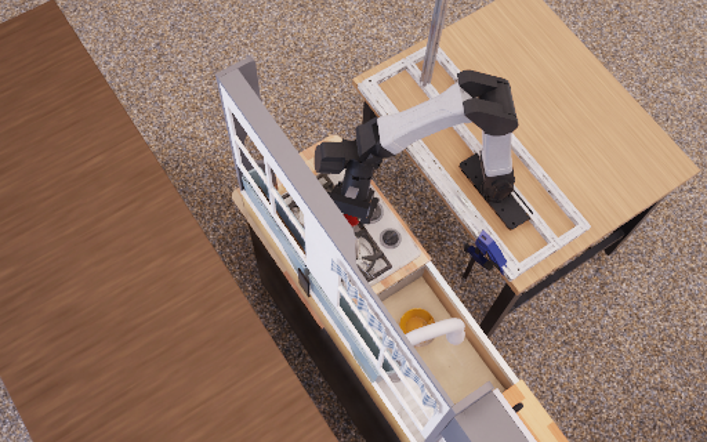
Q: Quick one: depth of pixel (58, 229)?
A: 1.61 m
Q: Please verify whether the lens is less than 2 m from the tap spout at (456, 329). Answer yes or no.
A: Yes
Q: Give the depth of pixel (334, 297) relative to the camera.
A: 1.44 m
